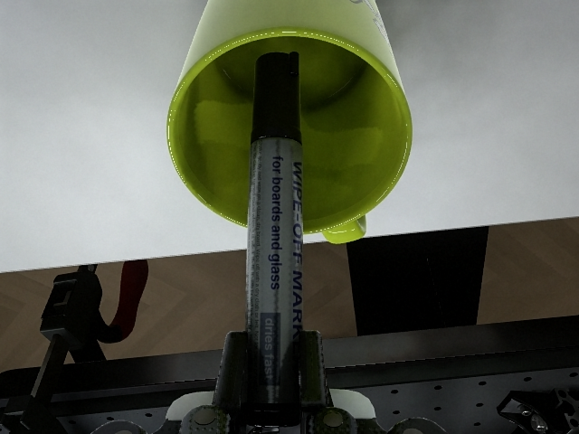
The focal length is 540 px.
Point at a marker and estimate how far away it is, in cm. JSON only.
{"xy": [268, 355], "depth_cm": 16.1}
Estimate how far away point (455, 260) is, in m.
0.764
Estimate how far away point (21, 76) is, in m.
0.272
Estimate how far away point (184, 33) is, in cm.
25.7
